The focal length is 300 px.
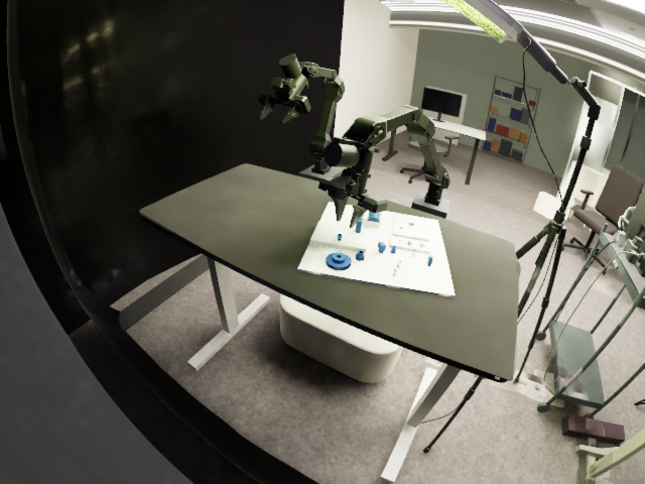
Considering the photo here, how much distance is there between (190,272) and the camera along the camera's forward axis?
1931 mm

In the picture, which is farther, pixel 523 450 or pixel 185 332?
pixel 185 332

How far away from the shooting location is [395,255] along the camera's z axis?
77.8cm

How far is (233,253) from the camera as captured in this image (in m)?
0.75

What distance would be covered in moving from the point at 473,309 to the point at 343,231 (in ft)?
1.34

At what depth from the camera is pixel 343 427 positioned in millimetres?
1155

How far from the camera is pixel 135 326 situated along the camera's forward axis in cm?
150.2

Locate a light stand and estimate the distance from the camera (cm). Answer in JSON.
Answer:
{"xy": [494, 25], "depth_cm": 55.3}

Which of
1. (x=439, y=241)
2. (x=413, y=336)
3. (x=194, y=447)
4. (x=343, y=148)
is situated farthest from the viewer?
(x=194, y=447)

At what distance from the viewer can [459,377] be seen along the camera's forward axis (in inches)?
54.15

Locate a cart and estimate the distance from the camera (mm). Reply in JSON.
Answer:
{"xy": [577, 380], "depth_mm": 1064}

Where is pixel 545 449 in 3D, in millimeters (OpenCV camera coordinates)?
(1125, 1043, 942)

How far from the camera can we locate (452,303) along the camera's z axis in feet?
2.10

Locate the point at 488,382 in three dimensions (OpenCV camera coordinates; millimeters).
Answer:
(907, 769, 1333)

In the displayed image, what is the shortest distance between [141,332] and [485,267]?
174.3 centimetres

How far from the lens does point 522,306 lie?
0.83 meters

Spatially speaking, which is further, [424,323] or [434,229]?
[434,229]

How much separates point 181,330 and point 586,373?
2.34 meters

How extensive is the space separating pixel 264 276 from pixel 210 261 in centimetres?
68.5
